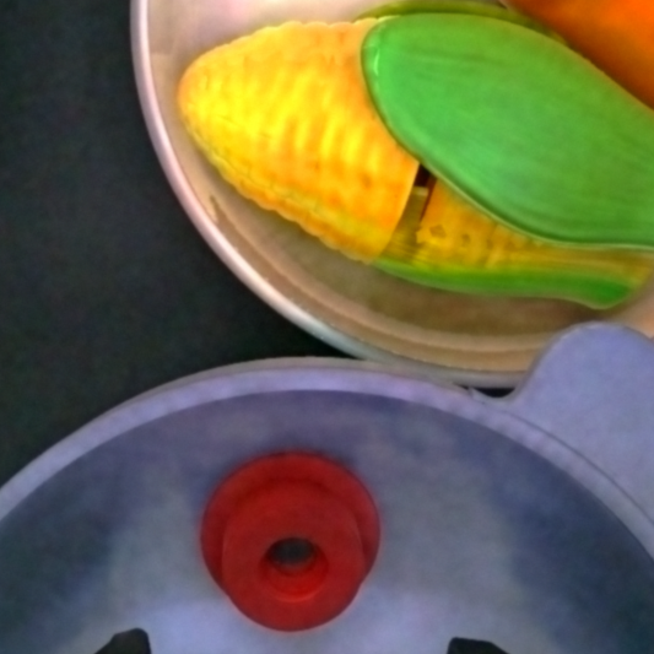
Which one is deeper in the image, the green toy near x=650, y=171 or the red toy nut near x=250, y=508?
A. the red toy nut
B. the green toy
A.
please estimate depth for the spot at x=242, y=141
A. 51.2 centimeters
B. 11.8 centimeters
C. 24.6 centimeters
B.
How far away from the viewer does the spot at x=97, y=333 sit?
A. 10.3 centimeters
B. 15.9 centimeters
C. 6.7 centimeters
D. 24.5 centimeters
B.
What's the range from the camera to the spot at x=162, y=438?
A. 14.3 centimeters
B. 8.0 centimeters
A.
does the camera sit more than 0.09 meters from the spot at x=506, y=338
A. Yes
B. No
A.
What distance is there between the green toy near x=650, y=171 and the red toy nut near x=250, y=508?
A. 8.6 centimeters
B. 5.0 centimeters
A.
